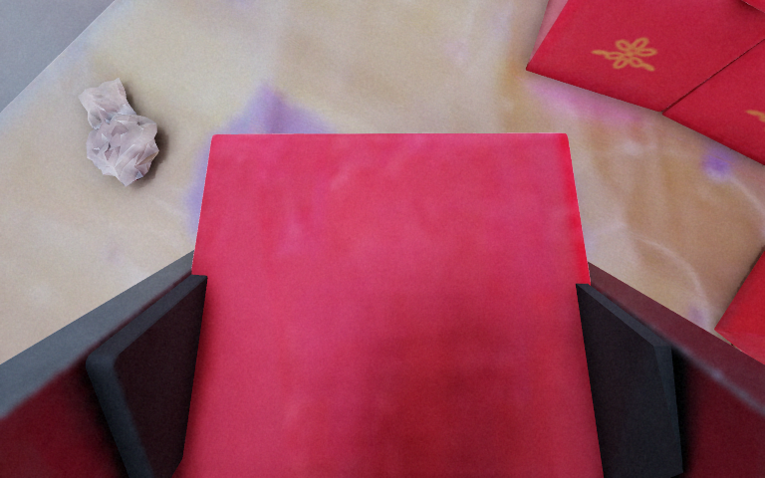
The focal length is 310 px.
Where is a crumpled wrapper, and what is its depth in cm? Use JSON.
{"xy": [120, 150], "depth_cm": 14.1}
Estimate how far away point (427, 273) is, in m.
0.050
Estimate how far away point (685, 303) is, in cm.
14.4
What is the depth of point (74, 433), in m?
0.032
